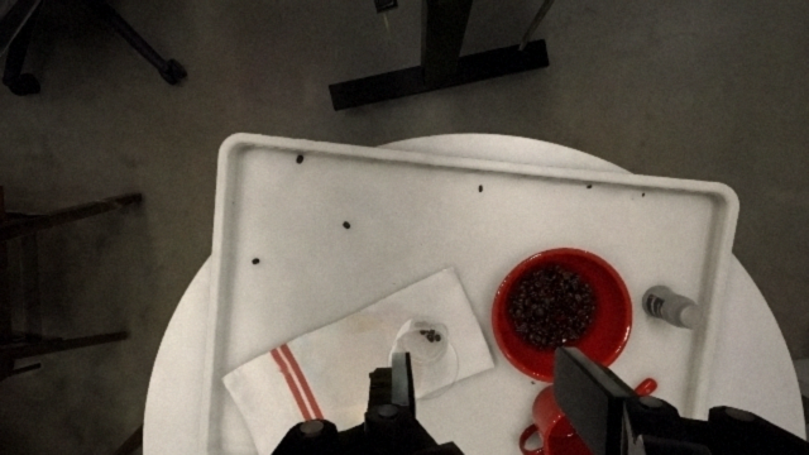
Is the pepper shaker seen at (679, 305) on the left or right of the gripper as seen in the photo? Right, as far as I can tell.
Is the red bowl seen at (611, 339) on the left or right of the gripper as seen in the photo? Right, as far as I can tell.
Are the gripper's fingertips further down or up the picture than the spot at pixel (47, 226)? The gripper's fingertips are further down in the picture.
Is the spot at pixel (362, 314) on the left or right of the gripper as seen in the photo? Left, as far as I can tell.
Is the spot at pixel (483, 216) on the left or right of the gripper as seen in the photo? Right, as far as I can tell.
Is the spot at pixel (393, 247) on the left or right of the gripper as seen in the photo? Left, as far as I can tell.
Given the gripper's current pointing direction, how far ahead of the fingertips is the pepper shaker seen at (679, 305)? 322 mm from the fingertips.
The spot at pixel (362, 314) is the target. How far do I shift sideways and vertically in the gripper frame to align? In gripper coordinates, pointing the fingers straight at the spot at pixel (362, 314) calls for a shift of 71 mm to the left and 108 mm down.
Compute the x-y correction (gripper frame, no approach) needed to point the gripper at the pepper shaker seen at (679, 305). The alignment correction needed for the pepper shaker seen at (679, 305) in the end effector's frame is 301 mm to the right and 75 mm down.
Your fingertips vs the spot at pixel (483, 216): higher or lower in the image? The fingertips are lower in the image.
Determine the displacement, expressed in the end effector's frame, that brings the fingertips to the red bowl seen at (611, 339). Move 235 mm to the right, 124 mm down and 344 mm forward.
